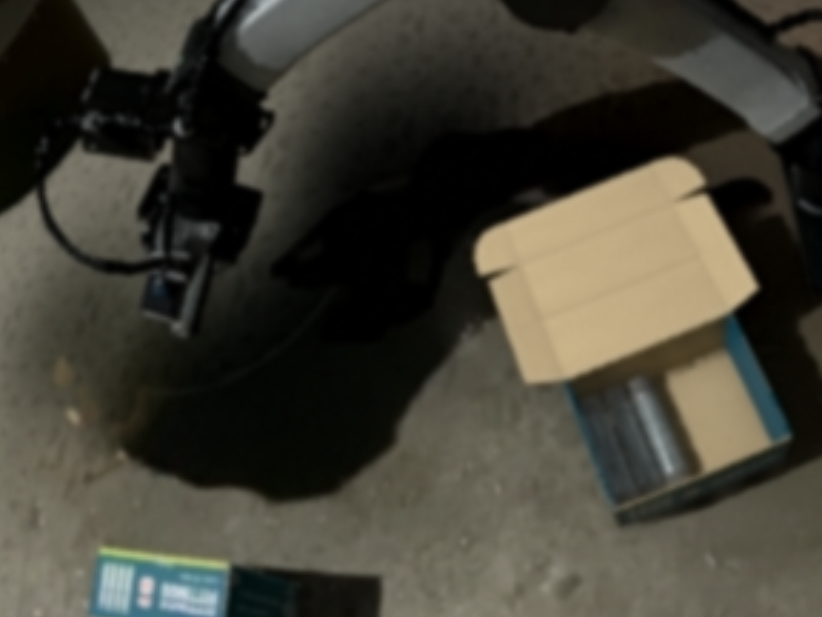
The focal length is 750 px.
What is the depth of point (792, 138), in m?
0.511
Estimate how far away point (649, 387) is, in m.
0.577
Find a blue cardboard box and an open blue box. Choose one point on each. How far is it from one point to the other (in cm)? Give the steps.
Blue cardboard box: at (181, 598), depth ≈ 51.5 cm
Open blue box: at (640, 309), depth ≈ 56.2 cm
Offset across the image ≈ 41.2 cm
Depth offset = 56.2 - 51.5 = 4.7 cm
Total distance = sqrt(offset across the image^2 + depth offset^2) = sqrt(41.2^2 + 4.7^2) = 41.5 cm
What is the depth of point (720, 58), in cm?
45.6
